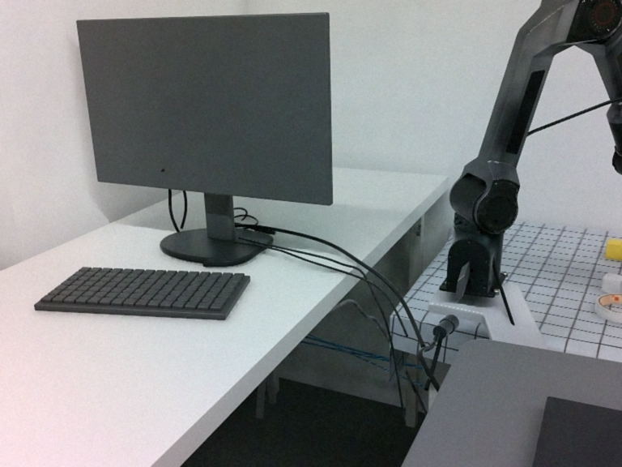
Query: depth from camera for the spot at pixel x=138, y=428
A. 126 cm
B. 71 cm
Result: B
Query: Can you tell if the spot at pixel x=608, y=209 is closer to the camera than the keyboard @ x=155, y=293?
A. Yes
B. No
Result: B
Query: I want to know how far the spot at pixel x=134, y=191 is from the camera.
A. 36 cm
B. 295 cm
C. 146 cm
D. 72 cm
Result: C
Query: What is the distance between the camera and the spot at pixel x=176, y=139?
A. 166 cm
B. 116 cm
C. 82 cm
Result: B
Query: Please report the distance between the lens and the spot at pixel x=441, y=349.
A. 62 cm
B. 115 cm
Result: B
